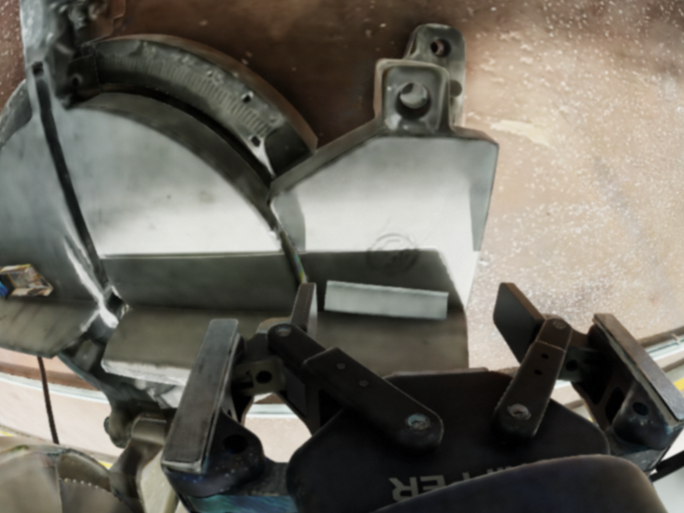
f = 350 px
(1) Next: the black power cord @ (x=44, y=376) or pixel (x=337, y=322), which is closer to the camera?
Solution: Pixel (x=337, y=322) is closer.
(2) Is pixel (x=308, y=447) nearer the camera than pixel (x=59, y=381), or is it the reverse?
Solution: Pixel (x=308, y=447), it seems.
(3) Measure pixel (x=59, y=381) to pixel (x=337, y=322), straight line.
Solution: About 19.7 in.
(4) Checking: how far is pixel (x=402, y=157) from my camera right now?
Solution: Its depth is about 5.8 in.
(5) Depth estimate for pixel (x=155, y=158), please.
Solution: Around 5.8 in.
